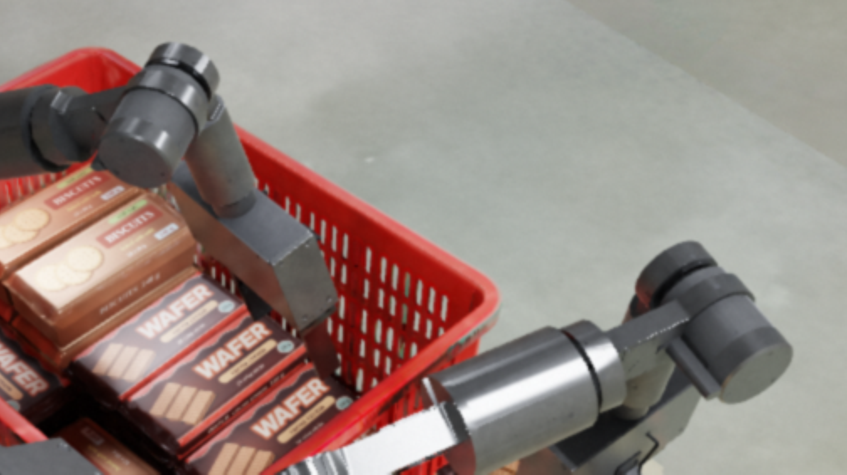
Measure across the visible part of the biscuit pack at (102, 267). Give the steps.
Real size: about 9.8 cm
Edges: (80, 231), (127, 306)
Size in the image = sqrt((127 - 80)^2 + (306 - 231)^2) = 89 px
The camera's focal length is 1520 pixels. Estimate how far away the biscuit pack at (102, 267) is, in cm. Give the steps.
Distance from the camera = focal length * real size / size in the image = 1520 * 9.8 / 89 = 167.4 cm
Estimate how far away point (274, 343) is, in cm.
164.4
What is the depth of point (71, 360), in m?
1.633
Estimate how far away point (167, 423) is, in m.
1.558
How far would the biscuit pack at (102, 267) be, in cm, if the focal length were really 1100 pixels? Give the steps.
Distance from the camera = focal length * real size / size in the image = 1100 * 9.8 / 89 = 121.1 cm
